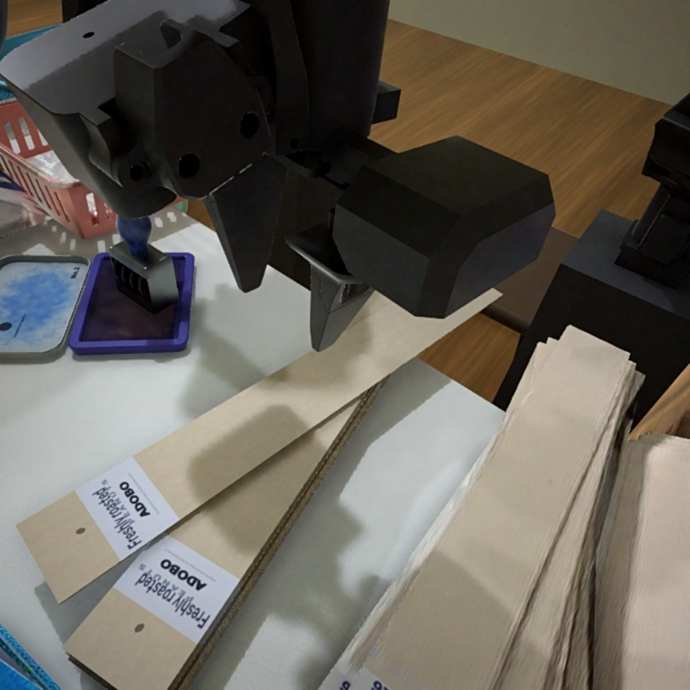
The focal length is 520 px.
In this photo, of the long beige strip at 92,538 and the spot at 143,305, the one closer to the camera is the long beige strip at 92,538.
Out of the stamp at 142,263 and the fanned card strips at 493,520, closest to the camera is the fanned card strips.
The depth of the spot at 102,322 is 36.4cm.
